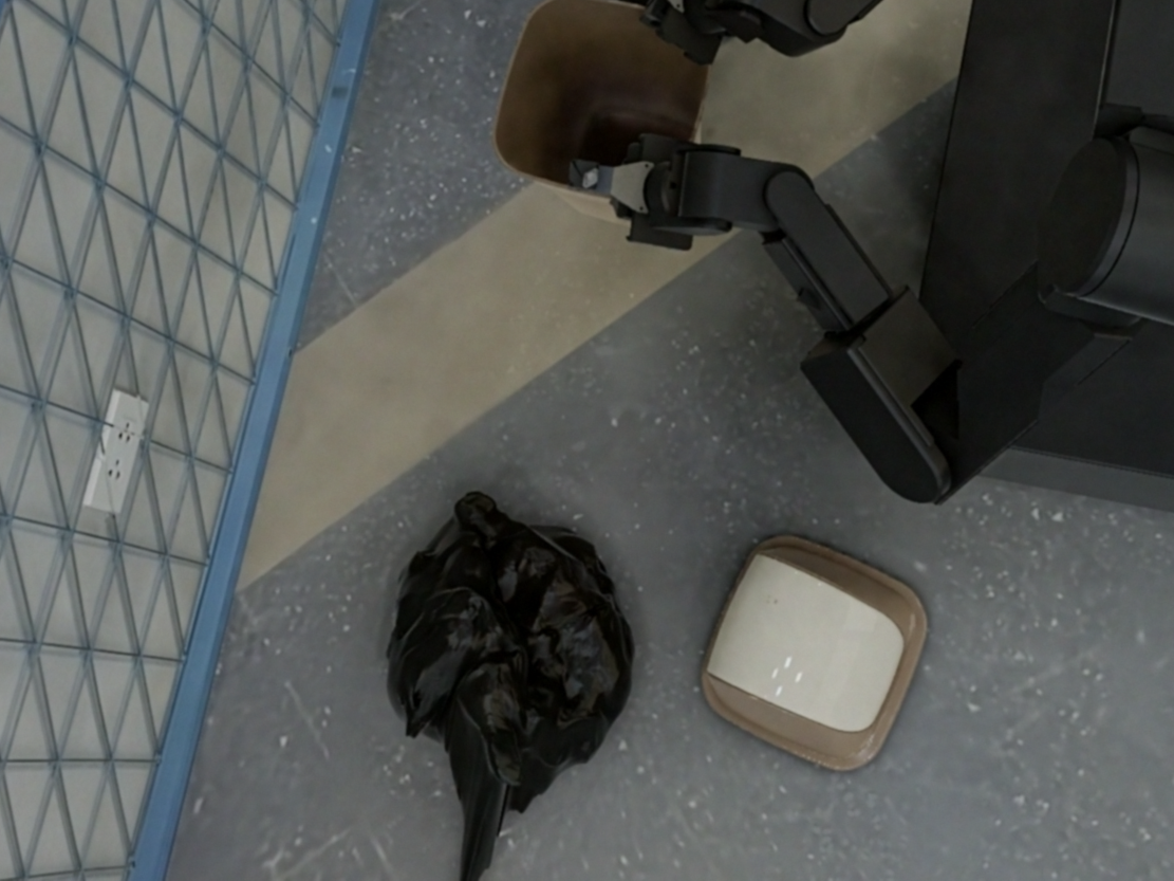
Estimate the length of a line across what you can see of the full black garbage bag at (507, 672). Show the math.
Actual span ≈ 26.2 cm
Opposite edges: (397, 716), (629, 625)
Apparent span = √((629 − 397)² + (716 − 625)²) = 249 px
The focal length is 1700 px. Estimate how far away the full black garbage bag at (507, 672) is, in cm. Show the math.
Depth = focal length × actual span ÷ apparent span = 1700 × 26.2 ÷ 249 = 178.9 cm
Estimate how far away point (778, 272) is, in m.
1.976
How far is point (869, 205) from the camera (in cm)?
197.8
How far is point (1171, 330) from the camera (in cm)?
162.8
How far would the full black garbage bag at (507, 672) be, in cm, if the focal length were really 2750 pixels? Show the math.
Depth = focal length × actual span ÷ apparent span = 2750 × 26.2 ÷ 249 = 289.4 cm
